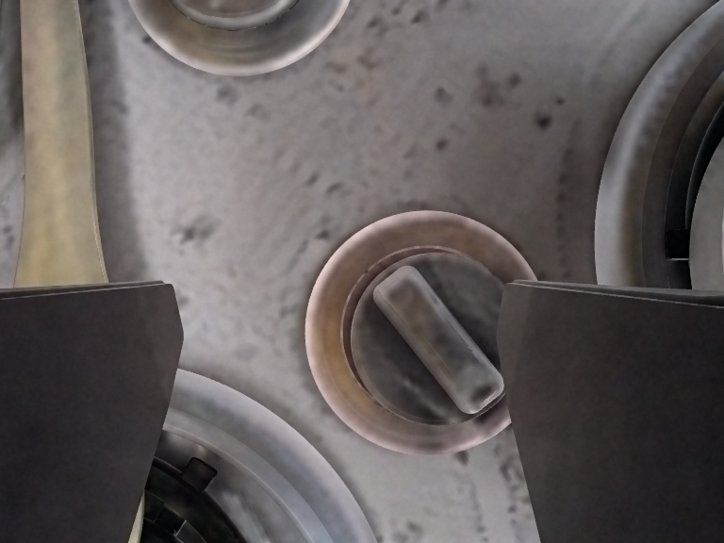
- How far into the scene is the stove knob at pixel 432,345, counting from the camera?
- 156 mm.
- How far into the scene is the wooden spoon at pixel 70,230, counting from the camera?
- 160 mm.
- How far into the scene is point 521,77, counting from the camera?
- 180 mm.
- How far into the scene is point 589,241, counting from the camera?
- 178 mm.
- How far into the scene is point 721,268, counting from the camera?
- 138 mm.
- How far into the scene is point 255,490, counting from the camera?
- 169 mm.
